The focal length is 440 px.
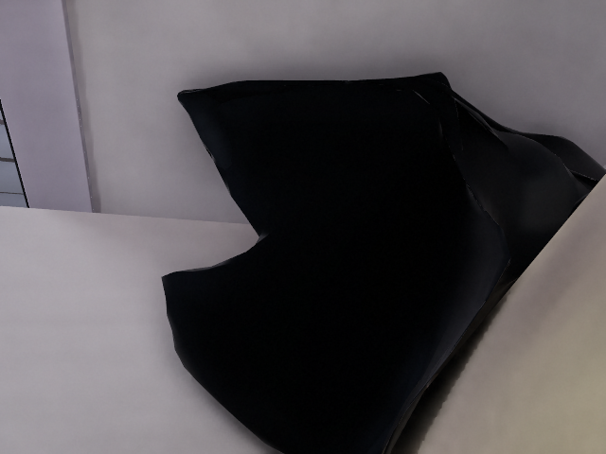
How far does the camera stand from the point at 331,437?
0.141m

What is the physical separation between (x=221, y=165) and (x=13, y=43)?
3.49 inches

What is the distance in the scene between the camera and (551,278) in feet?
0.265

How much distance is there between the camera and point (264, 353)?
0.143m

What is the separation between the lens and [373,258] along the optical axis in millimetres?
154

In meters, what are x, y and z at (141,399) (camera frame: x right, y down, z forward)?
(-0.056, 0.060, 0.152)

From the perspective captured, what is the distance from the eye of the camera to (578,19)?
192 mm

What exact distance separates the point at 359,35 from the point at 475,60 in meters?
0.057

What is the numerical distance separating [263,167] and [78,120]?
88 millimetres

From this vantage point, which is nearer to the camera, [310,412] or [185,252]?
[310,412]

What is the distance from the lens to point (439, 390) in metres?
0.120

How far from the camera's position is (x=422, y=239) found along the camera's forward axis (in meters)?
0.159

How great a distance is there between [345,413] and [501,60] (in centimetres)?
16.8

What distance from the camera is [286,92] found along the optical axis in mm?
163

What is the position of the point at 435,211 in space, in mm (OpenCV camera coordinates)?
(49, -6, 163)

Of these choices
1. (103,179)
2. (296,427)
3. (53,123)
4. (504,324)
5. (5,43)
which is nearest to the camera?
(504,324)

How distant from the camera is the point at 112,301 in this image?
17.7 centimetres

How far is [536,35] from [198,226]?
0.587 ft

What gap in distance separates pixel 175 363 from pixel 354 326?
0.227 ft

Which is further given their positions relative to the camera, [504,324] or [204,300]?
[204,300]

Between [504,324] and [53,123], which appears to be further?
[53,123]

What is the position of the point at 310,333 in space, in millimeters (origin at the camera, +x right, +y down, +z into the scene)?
(2, 35, 146)

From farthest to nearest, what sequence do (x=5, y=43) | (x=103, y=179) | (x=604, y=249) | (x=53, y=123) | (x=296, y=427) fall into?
(x=103, y=179) → (x=53, y=123) → (x=5, y=43) → (x=296, y=427) → (x=604, y=249)
